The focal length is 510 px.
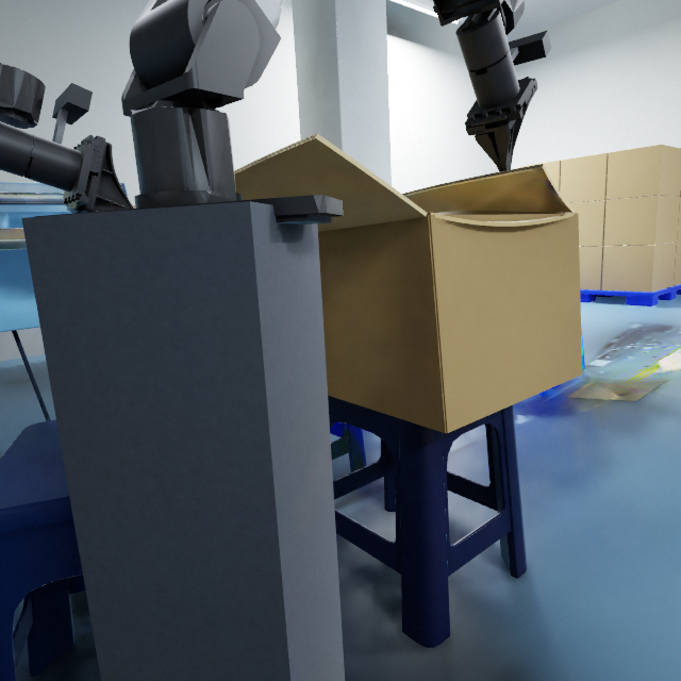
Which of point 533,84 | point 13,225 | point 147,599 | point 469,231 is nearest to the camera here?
point 147,599

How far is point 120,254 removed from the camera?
0.283m

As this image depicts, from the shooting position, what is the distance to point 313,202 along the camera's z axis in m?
0.292

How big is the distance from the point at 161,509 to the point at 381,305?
0.429m

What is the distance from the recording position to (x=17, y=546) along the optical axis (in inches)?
20.05

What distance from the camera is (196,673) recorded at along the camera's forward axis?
13.16 inches

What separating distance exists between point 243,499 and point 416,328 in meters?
0.385

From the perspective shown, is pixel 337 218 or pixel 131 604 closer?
pixel 131 604

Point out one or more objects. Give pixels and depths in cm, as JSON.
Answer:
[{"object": "blue stool", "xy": [408, 451], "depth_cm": 80.1}]

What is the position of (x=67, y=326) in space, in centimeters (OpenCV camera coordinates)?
(-16.2, -0.9, 30.0)

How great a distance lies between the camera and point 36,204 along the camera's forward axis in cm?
85.8

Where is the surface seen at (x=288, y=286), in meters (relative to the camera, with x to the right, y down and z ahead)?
(-0.033, -0.035, 0.325)

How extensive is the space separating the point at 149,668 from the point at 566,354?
2.324ft

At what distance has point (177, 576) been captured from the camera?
12.64 inches

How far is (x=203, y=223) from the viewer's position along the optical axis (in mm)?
270

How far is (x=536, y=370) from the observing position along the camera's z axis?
758 millimetres

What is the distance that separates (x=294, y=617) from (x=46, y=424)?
0.590 m
